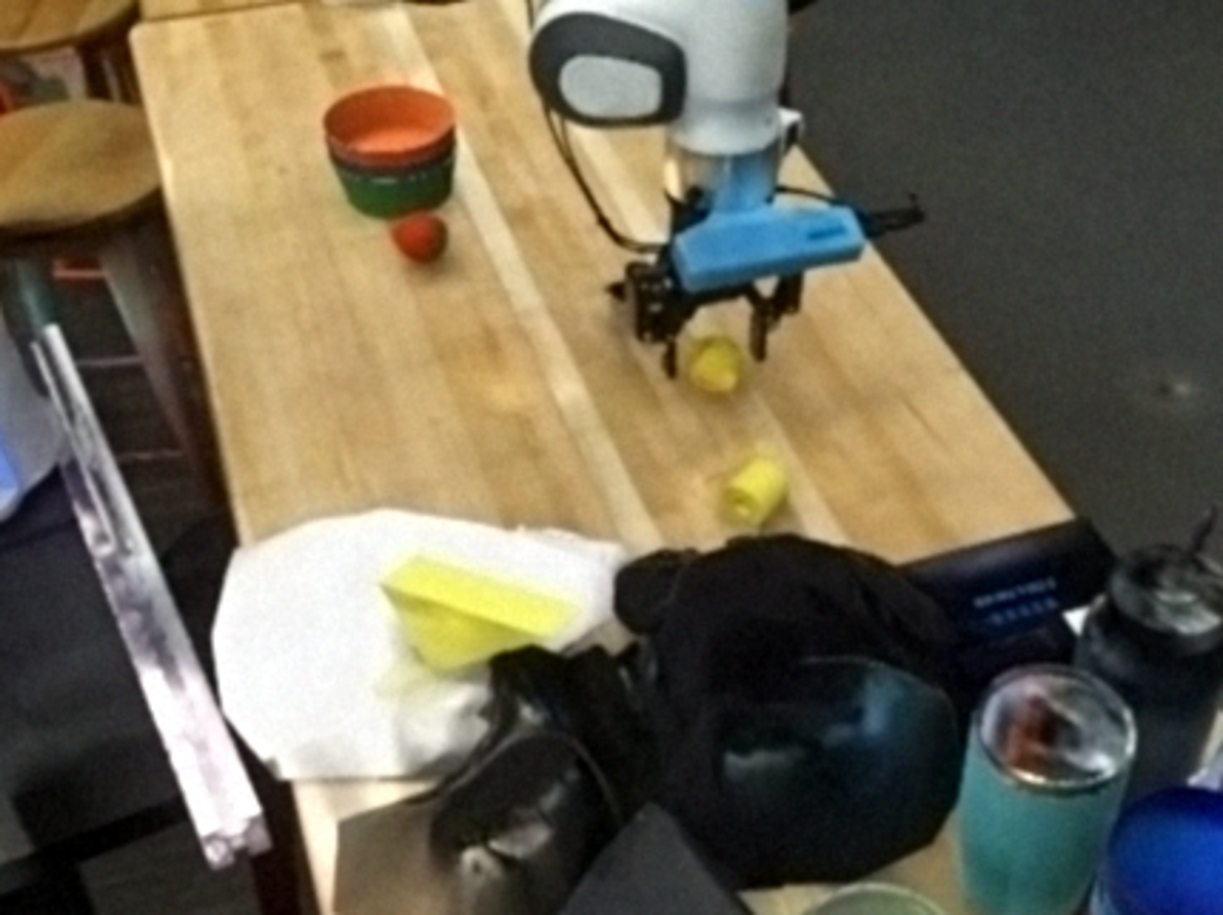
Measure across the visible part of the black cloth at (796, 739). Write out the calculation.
Real size: about 23.0 cm
Opposite edges: (777, 533), (810, 886)
Apparent size = sqrt((810 - 777)^2 + (886 - 533)^2) = 355 px
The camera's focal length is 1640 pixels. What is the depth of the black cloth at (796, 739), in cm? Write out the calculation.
Depth = focal length * real size / apparent size = 1640 * 23.0 / 355 = 106.3 cm
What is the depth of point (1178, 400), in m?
2.92
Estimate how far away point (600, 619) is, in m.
1.11
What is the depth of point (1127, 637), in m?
0.91
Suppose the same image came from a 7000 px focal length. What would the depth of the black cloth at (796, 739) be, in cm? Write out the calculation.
Depth = focal length * real size / apparent size = 7000 * 23.0 / 355 = 453.5 cm
